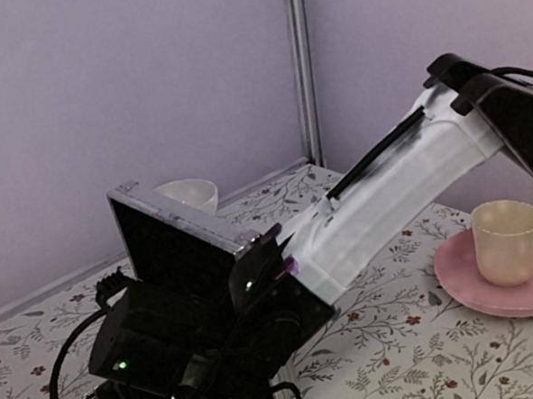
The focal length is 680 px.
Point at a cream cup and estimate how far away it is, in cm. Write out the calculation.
Location: (507, 261)
Endpoints: (506, 200), (506, 285)
Span in the image = 285 - 200 = 85 px
Actual span ≈ 11.4 cm
Depth = focal length × actual span / span in the image = 680 × 11.4 / 85 = 91.2 cm
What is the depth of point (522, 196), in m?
1.062
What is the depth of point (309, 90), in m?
1.289
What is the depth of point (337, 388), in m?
0.742
